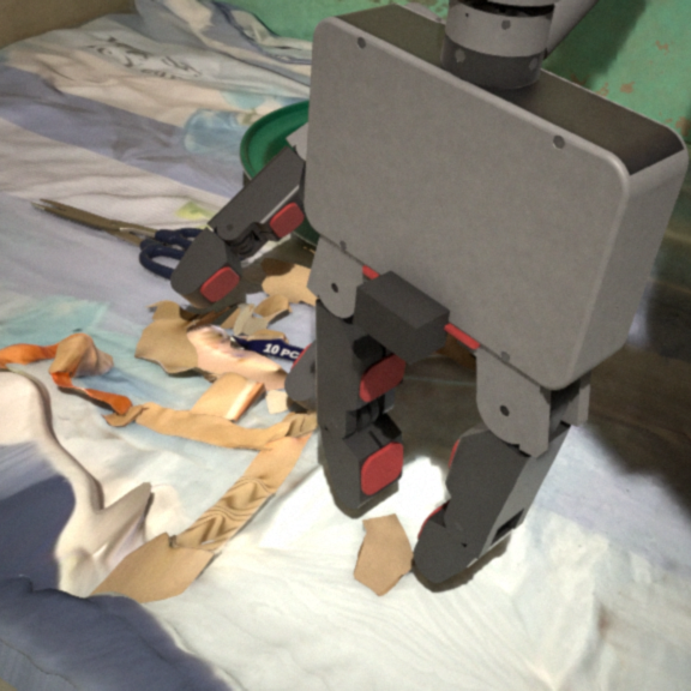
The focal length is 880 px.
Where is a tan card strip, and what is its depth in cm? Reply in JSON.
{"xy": [154, 419], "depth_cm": 65.8}
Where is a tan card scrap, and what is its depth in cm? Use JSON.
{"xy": [220, 397], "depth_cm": 66.8}
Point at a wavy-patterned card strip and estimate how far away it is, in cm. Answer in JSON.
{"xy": [180, 566], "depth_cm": 53.9}
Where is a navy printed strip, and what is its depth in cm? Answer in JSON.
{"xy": [275, 346], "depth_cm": 73.4}
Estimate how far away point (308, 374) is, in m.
0.645
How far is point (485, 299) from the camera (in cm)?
39.3
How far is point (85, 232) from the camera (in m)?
0.875
